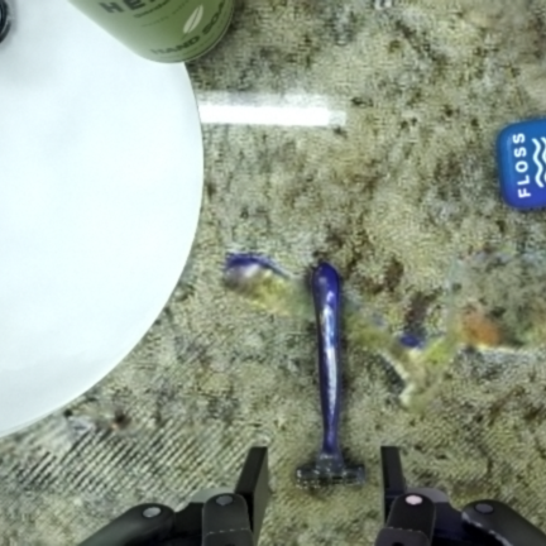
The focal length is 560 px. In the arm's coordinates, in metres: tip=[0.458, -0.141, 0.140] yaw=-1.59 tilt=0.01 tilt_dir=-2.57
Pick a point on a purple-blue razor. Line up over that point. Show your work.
Purple-blue razor: pixel (315, 477)
Spot straight below the gripper: (328, 392)
Gap right in the picture ~ -0.008 m
Gap up in the picture ~ -0.052 m
Picture right, in the arm's axes = (cos(yaw), sin(yaw)) = (cos(-1.59), sin(-1.59)) = (-0.019, -1.000)
Picture up, in the arm's axes = (-sin(yaw), cos(yaw)) = (1.000, -0.019)
Move = gap right * picture right + gap up * picture up = -0.008 * (-0.019, -1.000) + (-0.052) * (1.000, -0.019) = (-0.052, 0.009) m
Goal = tip + move = (0.458, -0.141) + (-0.052, 0.009) = (0.406, -0.132) m
Distance to move = sqrt((-0.052)**2 + 0.009**2) = 0.053 m
Lined up to begin with (within 0.02 m)? 0.053 >= 0.02, so no
